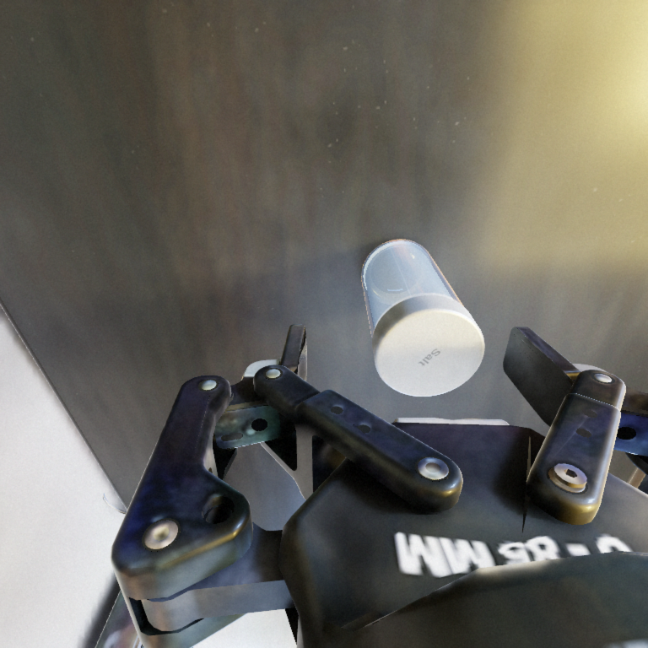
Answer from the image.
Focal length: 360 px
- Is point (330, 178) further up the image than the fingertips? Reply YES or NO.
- YES
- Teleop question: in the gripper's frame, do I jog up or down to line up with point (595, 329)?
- down
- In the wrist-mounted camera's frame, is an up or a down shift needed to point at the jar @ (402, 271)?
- up
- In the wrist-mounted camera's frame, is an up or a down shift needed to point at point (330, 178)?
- up
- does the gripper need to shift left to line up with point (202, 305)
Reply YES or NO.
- YES
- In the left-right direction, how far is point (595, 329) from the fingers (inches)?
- right 5.7 in
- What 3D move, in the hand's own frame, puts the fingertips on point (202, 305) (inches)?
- left 4.6 in, down 0.6 in and forward 2.6 in
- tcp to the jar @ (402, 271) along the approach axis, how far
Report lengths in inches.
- 0.5 in
